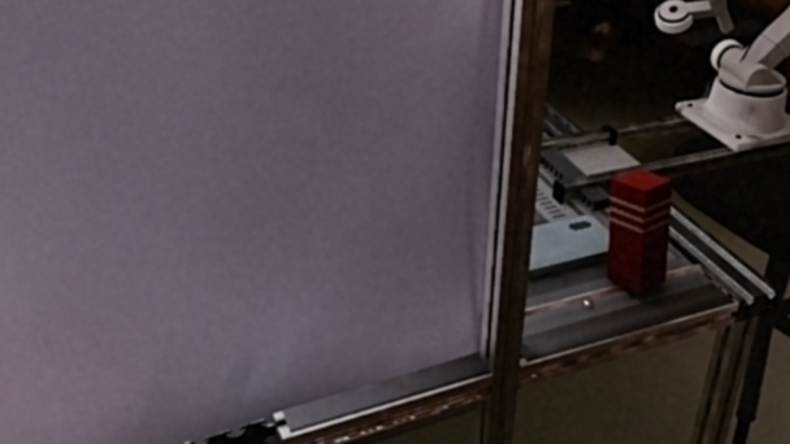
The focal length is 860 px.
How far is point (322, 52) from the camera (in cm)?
62.0
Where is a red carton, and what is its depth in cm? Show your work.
Pixel: (652, 196)
Edges: (638, 293), (641, 170)
Apparent span = √((641 - 638)² + (293 - 170)²) = 123 px
Real span ≈ 13.2 cm
Distance = focal length × real span / apparent span = 860 × 13.2 / 123 = 92.3 cm
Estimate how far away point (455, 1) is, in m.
0.650
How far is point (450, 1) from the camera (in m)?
0.648
